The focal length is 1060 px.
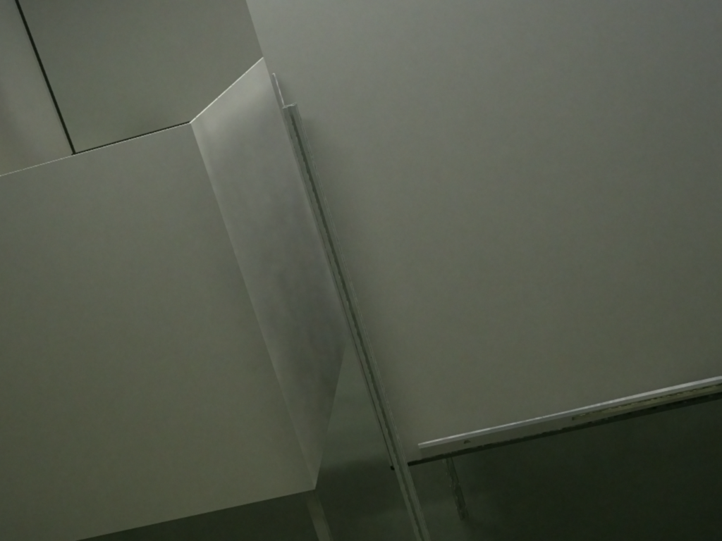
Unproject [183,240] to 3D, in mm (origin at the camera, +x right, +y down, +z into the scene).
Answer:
(-423, -72, 2520)

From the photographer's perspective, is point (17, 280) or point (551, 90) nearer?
point (551, 90)

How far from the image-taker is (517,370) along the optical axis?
2582 millimetres

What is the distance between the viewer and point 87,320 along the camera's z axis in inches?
102.70

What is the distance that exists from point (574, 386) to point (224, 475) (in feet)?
3.024

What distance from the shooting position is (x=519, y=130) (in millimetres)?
2387

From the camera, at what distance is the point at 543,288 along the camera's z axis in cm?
250.8

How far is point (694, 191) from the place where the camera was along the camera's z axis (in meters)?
2.403

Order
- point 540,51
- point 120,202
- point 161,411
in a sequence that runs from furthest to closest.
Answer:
point 161,411 > point 120,202 > point 540,51

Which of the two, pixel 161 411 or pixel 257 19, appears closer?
pixel 257 19

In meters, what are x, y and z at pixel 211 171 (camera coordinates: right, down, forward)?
(-0.353, -0.235, 2.499)

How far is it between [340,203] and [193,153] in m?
0.359

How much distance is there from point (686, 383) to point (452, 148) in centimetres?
82.1

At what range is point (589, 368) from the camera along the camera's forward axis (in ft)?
8.434

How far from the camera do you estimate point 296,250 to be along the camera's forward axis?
319.9 cm

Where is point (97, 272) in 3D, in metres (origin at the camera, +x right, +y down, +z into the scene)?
(-0.640, 0.006, 2.564)

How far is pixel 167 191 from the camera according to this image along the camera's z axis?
8.143 feet

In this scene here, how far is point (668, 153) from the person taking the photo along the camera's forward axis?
2378 millimetres

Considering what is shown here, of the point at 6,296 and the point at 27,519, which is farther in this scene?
the point at 27,519

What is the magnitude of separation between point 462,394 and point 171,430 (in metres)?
0.747

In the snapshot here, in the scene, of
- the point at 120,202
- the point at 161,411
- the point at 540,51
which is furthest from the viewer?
the point at 161,411

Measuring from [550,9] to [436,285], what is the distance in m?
0.687

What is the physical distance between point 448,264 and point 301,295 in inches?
28.57
